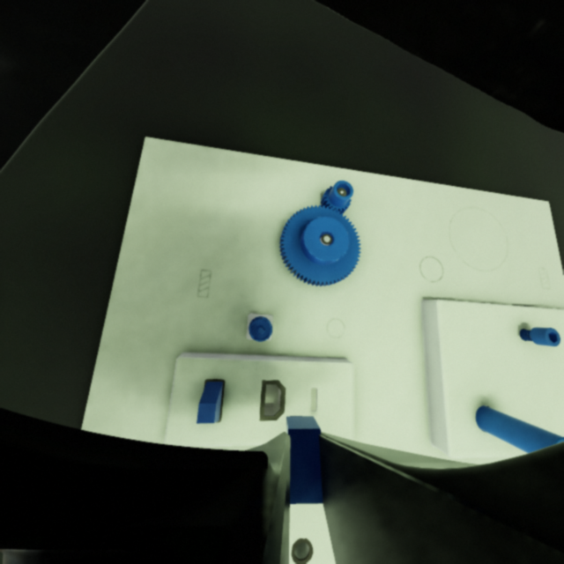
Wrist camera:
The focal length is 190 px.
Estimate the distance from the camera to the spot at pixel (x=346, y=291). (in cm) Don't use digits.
fifteen centimetres
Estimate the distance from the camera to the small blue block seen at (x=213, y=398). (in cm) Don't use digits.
eleven centimetres
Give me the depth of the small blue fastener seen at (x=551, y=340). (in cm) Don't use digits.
fourteen centimetres
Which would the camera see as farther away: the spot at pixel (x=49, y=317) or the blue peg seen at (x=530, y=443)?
the spot at pixel (x=49, y=317)
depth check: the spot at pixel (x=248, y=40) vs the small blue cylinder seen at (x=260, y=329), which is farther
the spot at pixel (x=248, y=40)
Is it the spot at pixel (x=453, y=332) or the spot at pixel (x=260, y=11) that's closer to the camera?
the spot at pixel (x=453, y=332)
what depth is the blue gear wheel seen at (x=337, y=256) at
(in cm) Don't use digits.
thirteen centimetres
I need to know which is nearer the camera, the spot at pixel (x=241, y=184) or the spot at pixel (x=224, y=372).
the spot at pixel (x=224, y=372)
